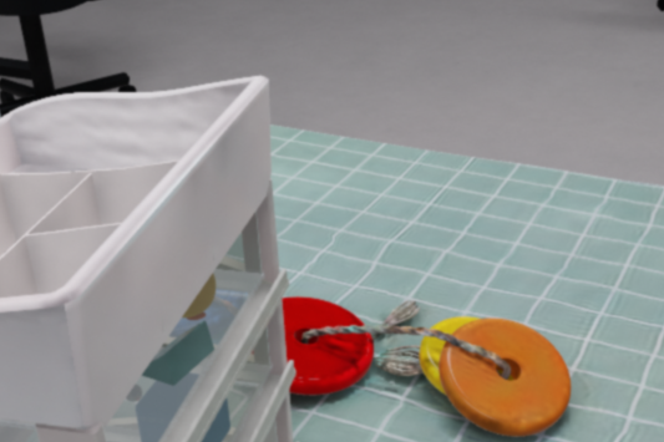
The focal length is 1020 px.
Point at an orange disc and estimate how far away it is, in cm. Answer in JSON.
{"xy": [538, 392], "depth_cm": 64.5}
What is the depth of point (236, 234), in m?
0.481
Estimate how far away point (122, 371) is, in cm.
37.2
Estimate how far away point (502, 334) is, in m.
0.669
